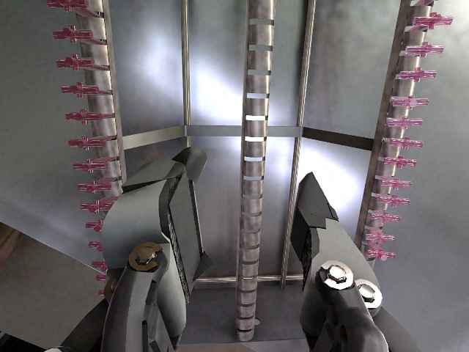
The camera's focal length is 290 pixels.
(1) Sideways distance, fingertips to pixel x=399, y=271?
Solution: Best guess: 157 millimeters to the right.
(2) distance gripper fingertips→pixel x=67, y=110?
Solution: Pixel x=67, y=110 is 164 millimeters away.
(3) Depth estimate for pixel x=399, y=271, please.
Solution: 298 millimeters, roughly.
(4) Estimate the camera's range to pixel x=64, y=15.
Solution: Maybe 197 millimeters.
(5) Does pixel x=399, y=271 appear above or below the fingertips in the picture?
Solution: Pixel x=399, y=271 appears below the fingertips in the picture.
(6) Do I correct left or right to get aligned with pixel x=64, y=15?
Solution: Should be left.
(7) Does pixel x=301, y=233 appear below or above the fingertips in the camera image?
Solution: In the camera image, pixel x=301, y=233 is below the fingertips.
